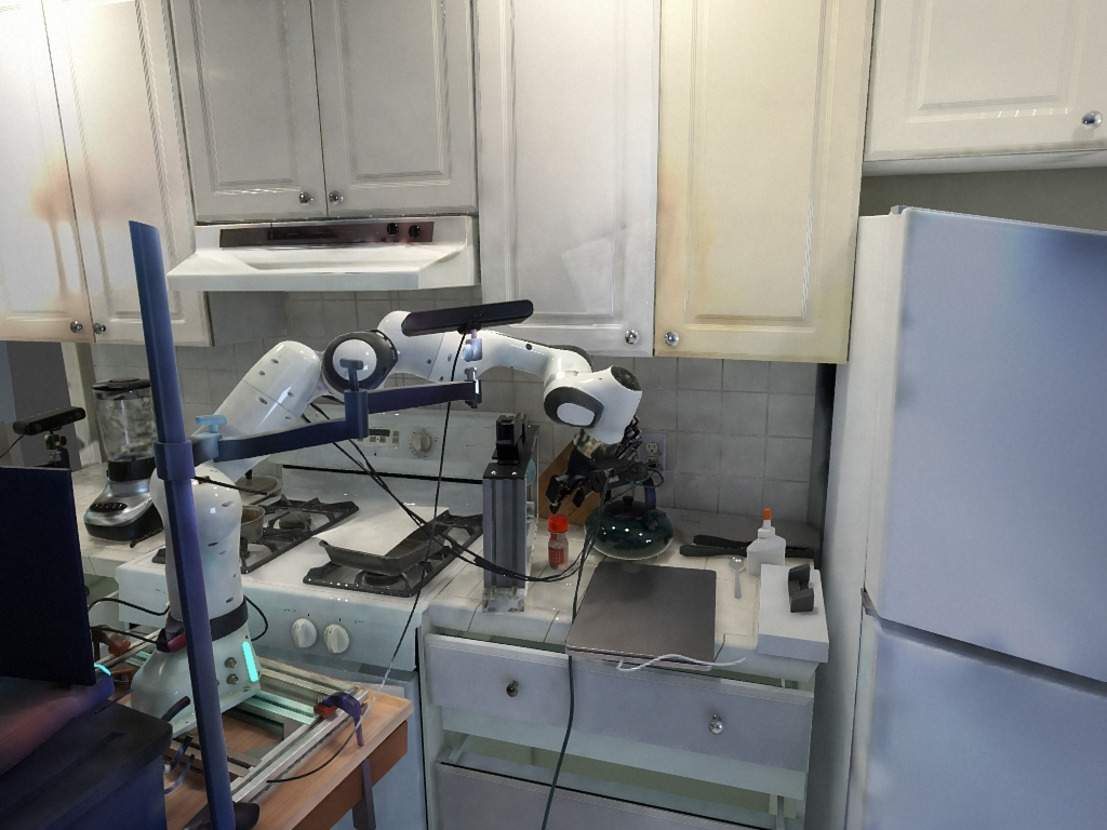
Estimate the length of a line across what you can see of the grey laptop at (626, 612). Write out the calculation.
True size ≈ 25.2 cm
Opposite edges: (578, 608), (715, 620)
Size in the image = sqrt((715 - 578)^2 + (620 - 608)^2) = 138 px
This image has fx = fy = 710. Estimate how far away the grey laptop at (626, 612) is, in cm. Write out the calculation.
Depth = focal length * true size / size in the image = 710 * 25.2 / 138 = 129.7 cm
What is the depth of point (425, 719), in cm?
141.7
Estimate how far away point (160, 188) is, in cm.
176.4
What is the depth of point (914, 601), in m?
0.910
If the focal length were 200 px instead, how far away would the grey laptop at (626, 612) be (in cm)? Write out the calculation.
Depth = focal length * true size / size in the image = 200 * 25.2 / 138 = 36.5 cm
